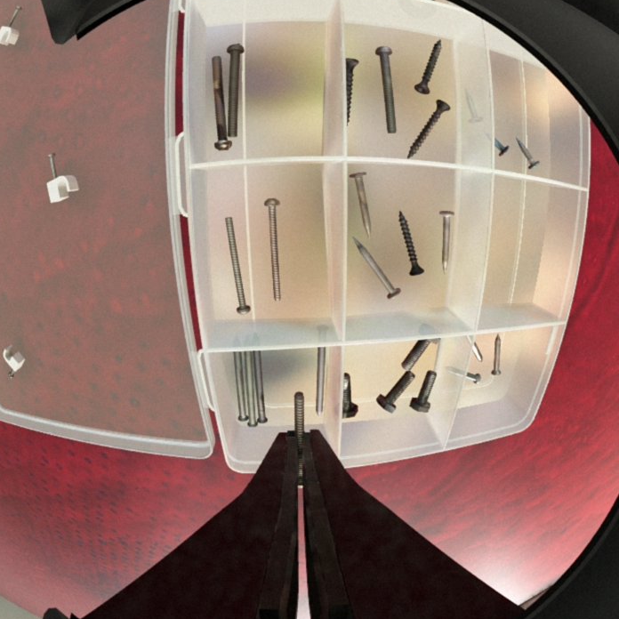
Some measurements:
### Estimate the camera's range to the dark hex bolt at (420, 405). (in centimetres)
Roughly 14.3 cm from the viewpoint.

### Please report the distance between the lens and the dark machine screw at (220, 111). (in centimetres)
I'd estimate 9.7 cm.

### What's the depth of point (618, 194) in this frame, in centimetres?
The depth is 12.5 cm.

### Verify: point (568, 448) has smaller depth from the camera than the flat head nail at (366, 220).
no

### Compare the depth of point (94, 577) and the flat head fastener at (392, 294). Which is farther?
Looks like point (94, 577).

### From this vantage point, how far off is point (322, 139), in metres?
Looks like 0.107 m.

